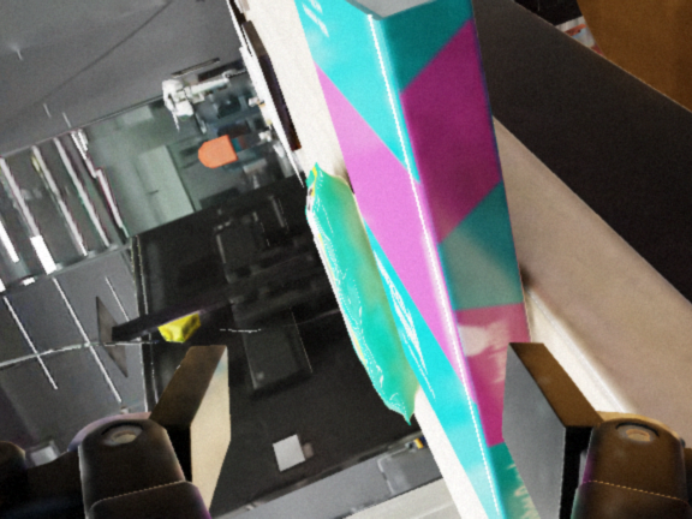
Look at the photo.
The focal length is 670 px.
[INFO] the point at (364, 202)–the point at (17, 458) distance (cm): 24.8
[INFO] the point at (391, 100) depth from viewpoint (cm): 18.0
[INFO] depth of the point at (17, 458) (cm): 8.9
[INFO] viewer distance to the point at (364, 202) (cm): 32.5
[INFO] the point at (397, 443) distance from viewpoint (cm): 189.9
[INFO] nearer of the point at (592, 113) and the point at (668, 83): point at (592, 113)
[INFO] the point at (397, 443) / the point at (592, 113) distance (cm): 169.9
